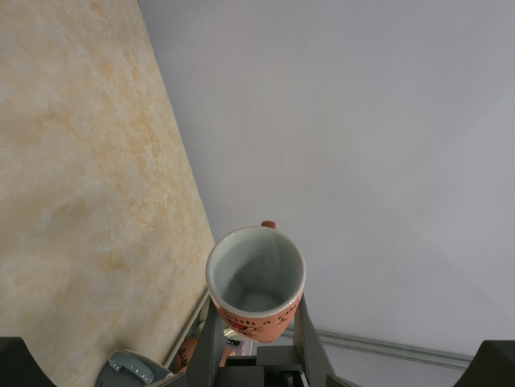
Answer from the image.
To aim the arm at the point at (243, 230), jog it 1.1 centimeters left and 5.2 centimeters up.
Only counting the approach direction, the point at (313, 72) is forward of the fingertip plane by 34.6 centimeters.
Measured sideways from the fingers, the position of the point at (271, 172) is 2.6 centimeters right.
The axial distance from the jaws to the point at (243, 230) is 7.9 centimeters.
